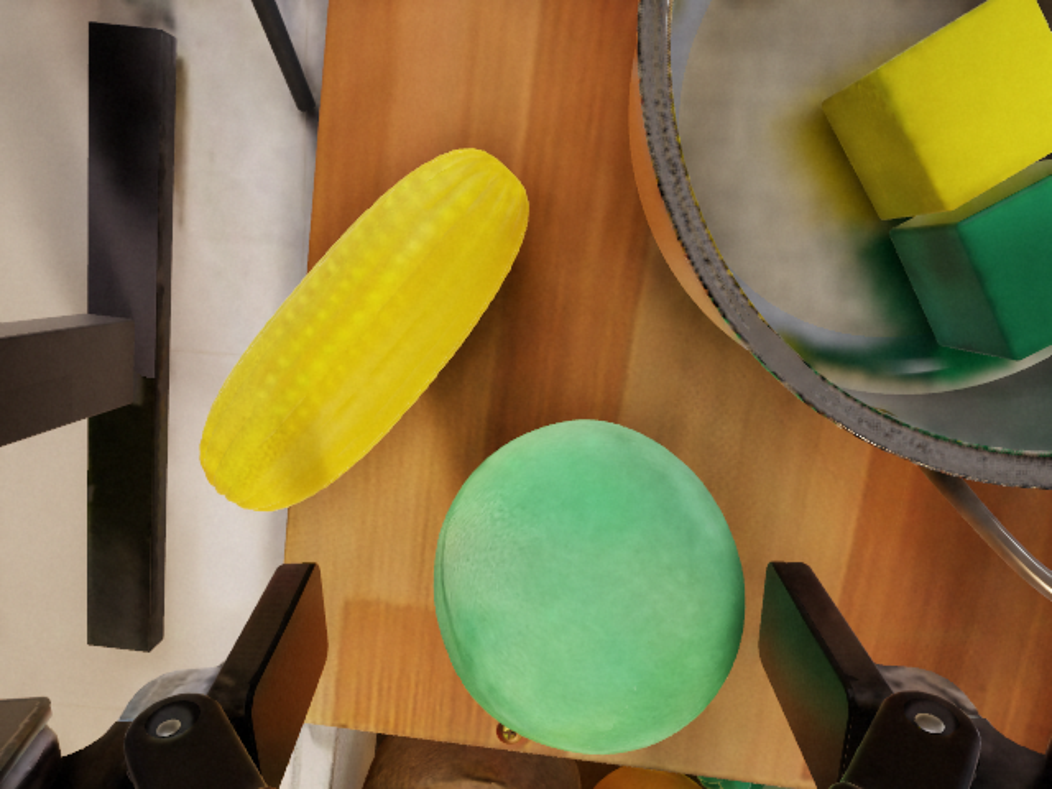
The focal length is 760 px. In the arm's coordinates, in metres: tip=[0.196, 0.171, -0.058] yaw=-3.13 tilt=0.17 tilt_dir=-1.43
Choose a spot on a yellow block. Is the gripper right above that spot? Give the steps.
Yellow block: pixel (903, 132)
Where the gripper would land: (542, 516)
Error right in the picture ≈ 0.065 m
Error up in the picture ≈ 0.084 m
Picture right, in the arm's axes = (cos(yaw), sin(yaw)) = (cos(-3.13), sin(-3.13)) = (-1.000, -0.012)
Picture up, in the arm's axes = (-sin(yaw), cos(yaw)) = (0.012, -1.000)
Move = error right * picture right + error up * picture up = 0.065 * (-1.000, -0.012) + 0.084 * (0.012, -1.000) = (-0.064, -0.085) m
Target = tip + move = (0.196, 0.171) + (-0.064, -0.085) = (0.132, 0.086) m
Distance to move = sqrt((-0.064)^2 + (-0.085)^2) = 0.106 m
Lined up (within 0.02 m)? 0.106 >= 0.02, so no
